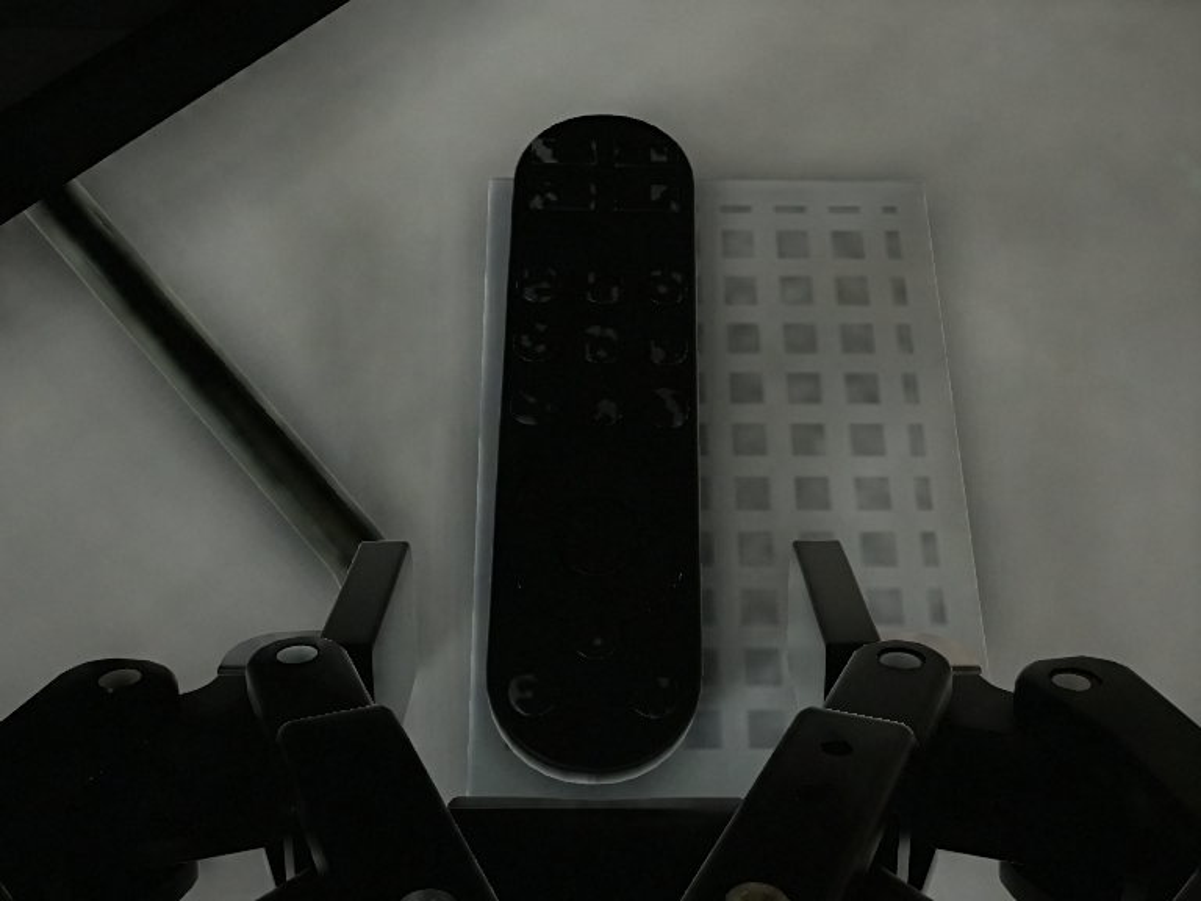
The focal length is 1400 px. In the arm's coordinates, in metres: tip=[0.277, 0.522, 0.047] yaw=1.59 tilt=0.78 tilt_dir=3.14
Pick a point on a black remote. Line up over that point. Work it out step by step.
Black remote: pixel (582, 402)
Spot straight below the gripper: (599, 609)
Error right in the picture ≈ -0.002 m
Error up in the picture ≈ 0.037 m
Picture right, in the arm's axes = (cos(yaw), sin(yaw)) = (cos(1.59), sin(1.59)) = (-0.019, 1.000)
Picture up, in the arm's axes = (-sin(yaw), cos(yaw)) = (-1.000, -0.019)
Move = error right * picture right + error up * picture up = -0.002 * (-0.019, 1.000) + 0.037 * (-1.000, -0.019) = (-0.037, -0.003) m
Goal = tip + move = (0.277, 0.522) + (-0.037, -0.003) = (0.240, 0.519) m
Length of the move = sqrt((-0.037)^2 + (-0.003)^2) = 0.037 m
Lined up before moving (within 0.02 m)? 0.037 >= 0.02, so no
